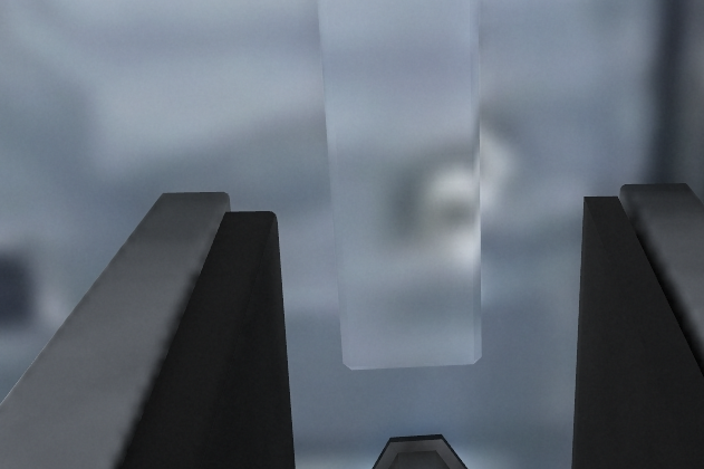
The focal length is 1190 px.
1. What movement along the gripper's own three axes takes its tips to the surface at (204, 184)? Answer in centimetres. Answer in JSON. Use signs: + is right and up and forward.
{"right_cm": -1.5, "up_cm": 1.0, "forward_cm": 0.7}
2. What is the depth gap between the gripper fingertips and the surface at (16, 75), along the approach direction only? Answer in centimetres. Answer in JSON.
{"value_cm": 0.6}
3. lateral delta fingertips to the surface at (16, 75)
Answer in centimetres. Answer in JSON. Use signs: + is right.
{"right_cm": -2.6}
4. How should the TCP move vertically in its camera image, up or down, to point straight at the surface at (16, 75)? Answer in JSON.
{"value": "up"}
